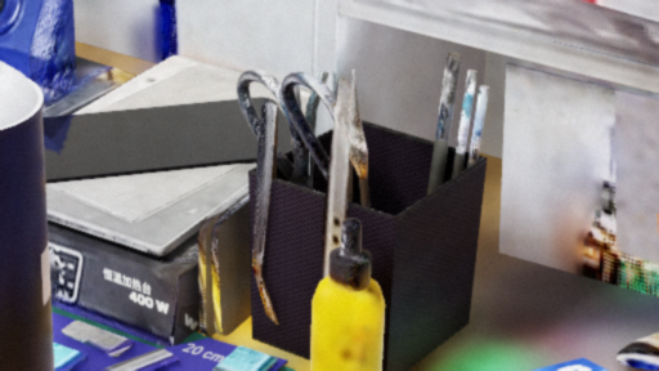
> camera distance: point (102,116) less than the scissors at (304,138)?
no
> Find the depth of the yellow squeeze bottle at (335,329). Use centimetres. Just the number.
88.3
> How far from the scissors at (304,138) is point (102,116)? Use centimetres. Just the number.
20.1
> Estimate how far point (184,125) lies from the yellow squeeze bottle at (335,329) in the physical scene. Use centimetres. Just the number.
22.2
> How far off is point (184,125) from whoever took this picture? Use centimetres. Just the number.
106.1
